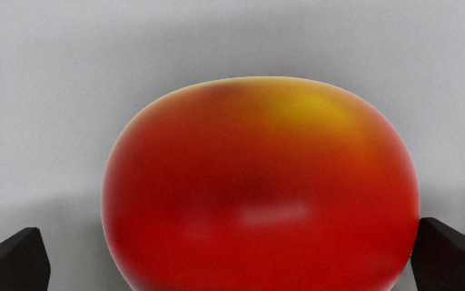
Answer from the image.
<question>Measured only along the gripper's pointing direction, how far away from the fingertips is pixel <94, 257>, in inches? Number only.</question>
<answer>1.3</answer>
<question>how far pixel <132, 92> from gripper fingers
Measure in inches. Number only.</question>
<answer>2.3</answer>
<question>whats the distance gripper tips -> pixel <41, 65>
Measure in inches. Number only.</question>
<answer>3.2</answer>
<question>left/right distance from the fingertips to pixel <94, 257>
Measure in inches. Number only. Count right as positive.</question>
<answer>-1.7</answer>
